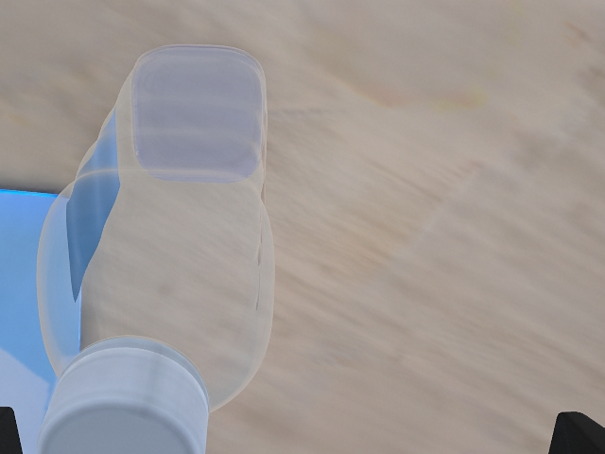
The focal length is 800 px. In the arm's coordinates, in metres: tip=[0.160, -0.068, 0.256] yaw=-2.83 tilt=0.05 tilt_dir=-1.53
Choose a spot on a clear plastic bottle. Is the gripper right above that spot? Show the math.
Clear plastic bottle: at (193, 158)
Spot straight below the gripper: (269, 32)
Offset right in the picture ≈ -0.021 m
Offset up in the picture ≈ -0.004 m
Picture right, in the arm's axes = (cos(yaw), sin(yaw)) = (cos(-2.83), sin(-2.83)) = (-0.952, -0.307)
Picture up, in the arm's axes = (-sin(yaw), cos(yaw)) = (0.307, -0.952)
Move = offset right · picture right + offset up · picture up = -0.021 · (-0.952, -0.307) + (-0.004) · (0.307, -0.952) = (0.019, 0.010) m
New position = tip + move = (0.160, -0.068) + (0.019, 0.010) = (0.179, -0.058) m
Distance to move = √(0.019² + 0.010²) = 0.021 m
Lined up (within 0.02 m)? 0.021 ≥ 0.02, so no
